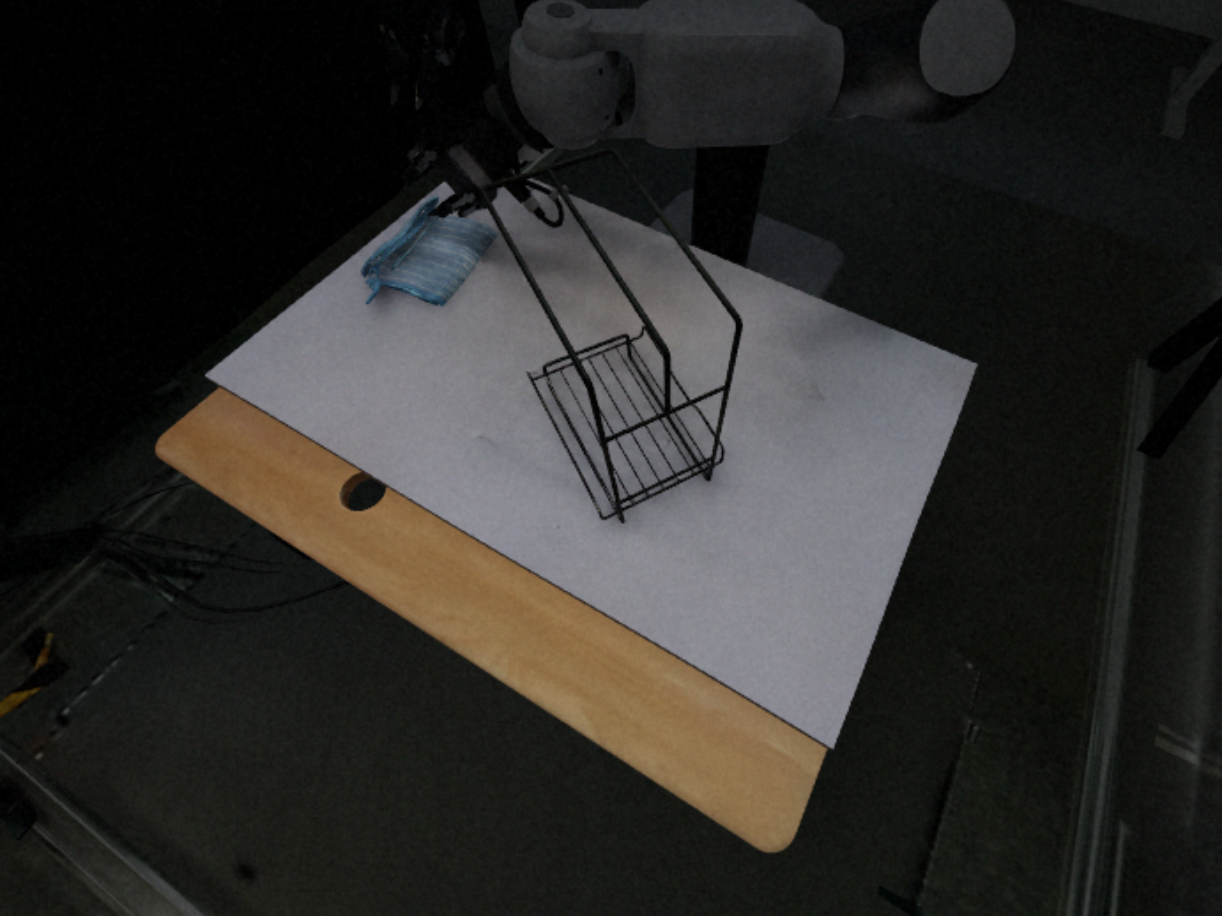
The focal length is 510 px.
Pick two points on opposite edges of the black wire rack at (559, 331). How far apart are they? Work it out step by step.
Physical span ≈ 28.6 cm
Opposite edges: (543, 166), (698, 475)
Span in pixels = √((698 - 543)² + (475 - 166)²) = 346 px
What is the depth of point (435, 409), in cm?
59.0
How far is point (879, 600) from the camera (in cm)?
50.8
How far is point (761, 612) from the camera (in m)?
0.498
